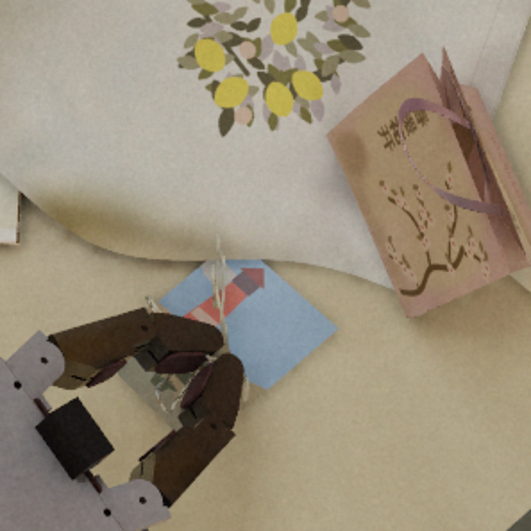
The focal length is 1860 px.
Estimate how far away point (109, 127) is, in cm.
135.3
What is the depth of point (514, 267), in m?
1.34
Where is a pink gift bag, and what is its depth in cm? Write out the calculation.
Position in the image: (417, 220)
Endpoints: (388, 80), (479, 287)
Size in the image = sqrt((479 - 388)^2 + (287 - 80)^2) = 226 px
Physical size ≈ 14.9 cm
Depth = focal length * physical size / size in the image = 1860 * 14.9 / 226 = 122.6 cm
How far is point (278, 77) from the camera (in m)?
1.37
